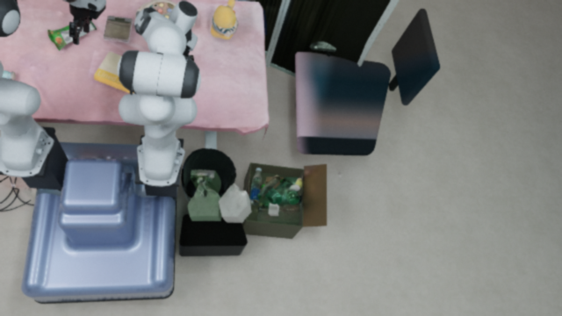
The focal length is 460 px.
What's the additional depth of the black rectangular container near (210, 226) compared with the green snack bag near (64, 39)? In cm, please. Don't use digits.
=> Thirty-two centimetres
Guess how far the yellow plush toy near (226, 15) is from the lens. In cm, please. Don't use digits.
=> Two hundred five centimetres
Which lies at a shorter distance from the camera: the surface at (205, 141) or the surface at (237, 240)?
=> The surface at (237, 240)
